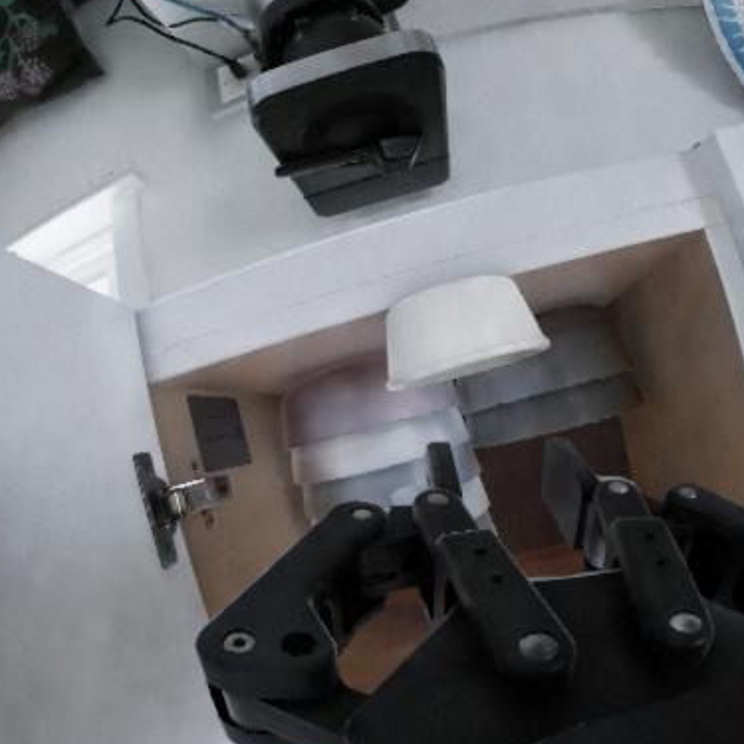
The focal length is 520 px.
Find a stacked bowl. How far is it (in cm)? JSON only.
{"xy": [330, 457], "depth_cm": 42.0}
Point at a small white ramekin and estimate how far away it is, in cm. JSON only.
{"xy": [473, 308], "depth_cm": 24.8}
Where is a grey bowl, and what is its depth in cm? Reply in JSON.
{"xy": [592, 397], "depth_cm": 39.9}
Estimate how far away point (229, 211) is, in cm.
68.9
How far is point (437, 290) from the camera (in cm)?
25.4
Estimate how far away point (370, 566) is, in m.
0.116
